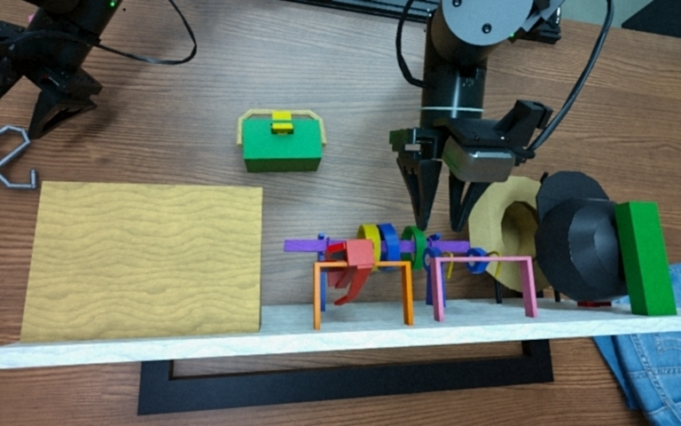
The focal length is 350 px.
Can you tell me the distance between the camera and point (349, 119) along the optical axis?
1.965 feet

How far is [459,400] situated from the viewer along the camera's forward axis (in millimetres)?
545

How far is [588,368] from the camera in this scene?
0.593 m

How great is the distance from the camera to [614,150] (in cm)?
68.8

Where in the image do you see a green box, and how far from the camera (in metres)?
[277, 152], 0.489 metres

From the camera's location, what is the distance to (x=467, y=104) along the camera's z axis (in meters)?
0.306

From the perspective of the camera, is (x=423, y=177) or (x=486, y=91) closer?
(x=423, y=177)

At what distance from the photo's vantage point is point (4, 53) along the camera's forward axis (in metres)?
0.334

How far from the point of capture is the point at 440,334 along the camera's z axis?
0.880 ft

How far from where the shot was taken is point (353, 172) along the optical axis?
0.582 m

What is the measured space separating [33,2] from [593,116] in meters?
0.875

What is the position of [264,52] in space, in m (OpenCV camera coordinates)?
(-0.129, -0.272, 0.593)

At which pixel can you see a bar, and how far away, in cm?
(304, 247), 42.6 cm

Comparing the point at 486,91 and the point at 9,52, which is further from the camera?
the point at 486,91

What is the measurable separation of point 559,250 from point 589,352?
36.2 centimetres

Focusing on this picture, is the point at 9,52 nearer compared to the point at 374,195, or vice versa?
the point at 9,52

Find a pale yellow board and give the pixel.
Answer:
[110,271]

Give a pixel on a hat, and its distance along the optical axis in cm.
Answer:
[593,248], 34.9 cm

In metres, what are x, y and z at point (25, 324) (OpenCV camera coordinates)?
(-0.213, 0.075, 0.235)

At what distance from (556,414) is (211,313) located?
601mm

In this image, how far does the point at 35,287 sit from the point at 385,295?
429 mm
